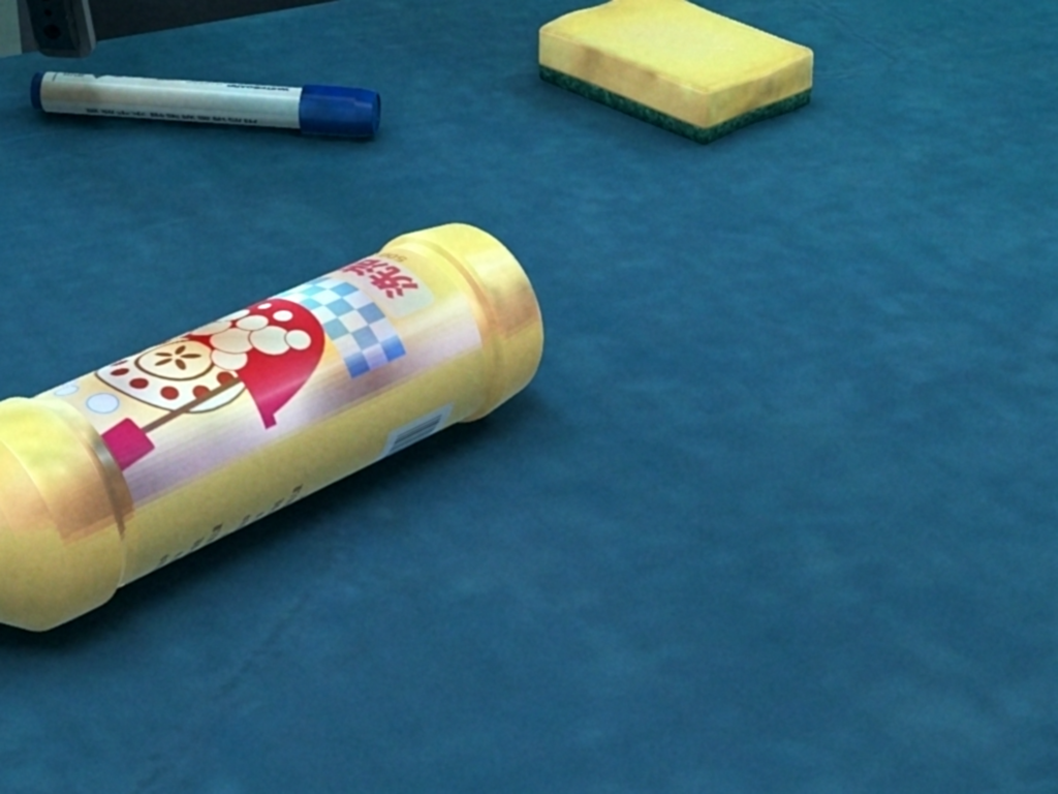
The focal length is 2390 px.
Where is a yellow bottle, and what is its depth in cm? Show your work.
Location: (311, 359)
Opposite edges: (202, 325), (290, 503)
Apparent size = sqrt((290 - 202)^2 + (503 - 325)^2) = 199 px
Real size ≈ 5.6 cm
Depth = focal length * real size / apparent size = 2390 * 5.6 / 199 = 67.3 cm
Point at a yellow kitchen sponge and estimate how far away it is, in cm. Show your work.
Location: (686, 81)
Opposite edges: (555, 19), (792, 110)
Apparent size = sqrt((792 - 555)^2 + (110 - 19)^2) = 254 px
Real size ≈ 10.5 cm
Depth = focal length * real size / apparent size = 2390 * 10.5 / 254 = 98.8 cm
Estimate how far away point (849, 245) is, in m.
0.860
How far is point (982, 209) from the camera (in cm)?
88.8
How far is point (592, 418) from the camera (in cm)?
75.1
